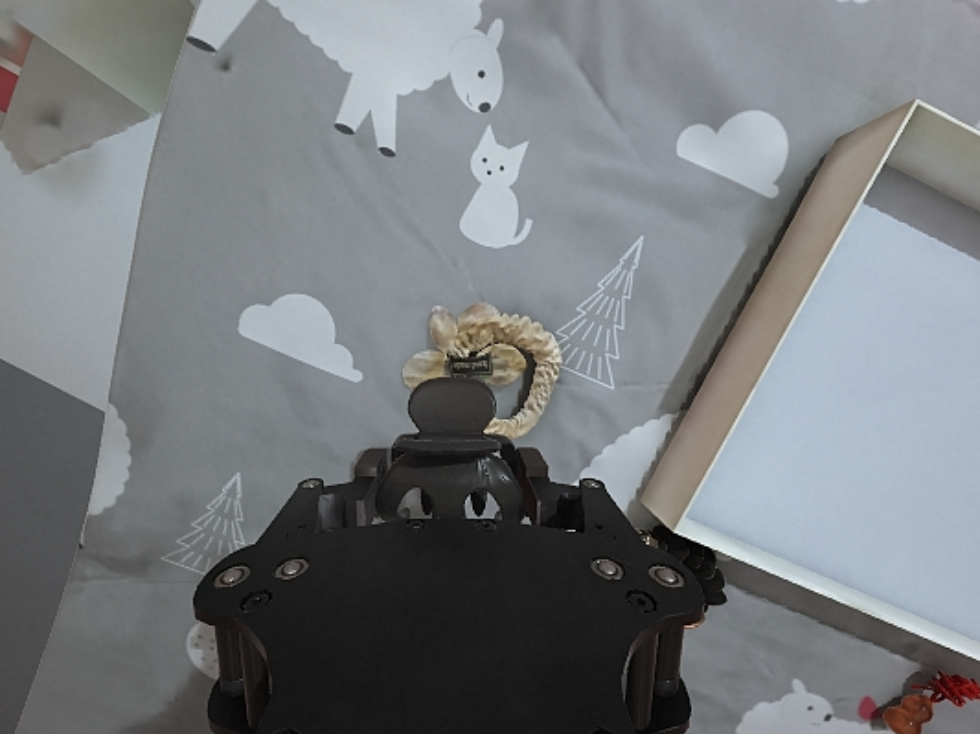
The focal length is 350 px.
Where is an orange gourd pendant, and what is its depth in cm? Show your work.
Pixel: (905, 716)
Edge pixels: (891, 730), (931, 703)
Apparent size = sqrt((931 - 891)**2 + (730 - 703)**2) = 48 px
True size ~ 3.3 cm
Depth = focal length * true size / apparent size = 350 * 3.3 / 48 = 24.1 cm
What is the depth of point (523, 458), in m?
0.12
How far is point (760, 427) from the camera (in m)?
0.22
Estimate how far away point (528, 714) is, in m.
0.04
